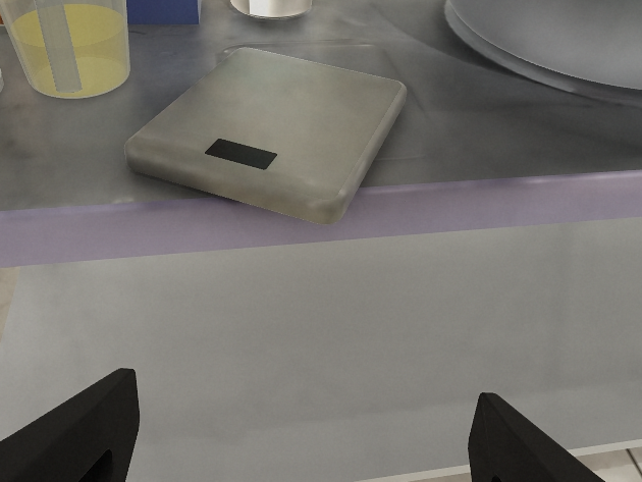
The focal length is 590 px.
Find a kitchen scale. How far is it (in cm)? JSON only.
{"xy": [234, 148], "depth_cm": 35.6}
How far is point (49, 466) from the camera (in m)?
0.077
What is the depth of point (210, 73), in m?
0.426
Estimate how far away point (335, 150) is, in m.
0.361
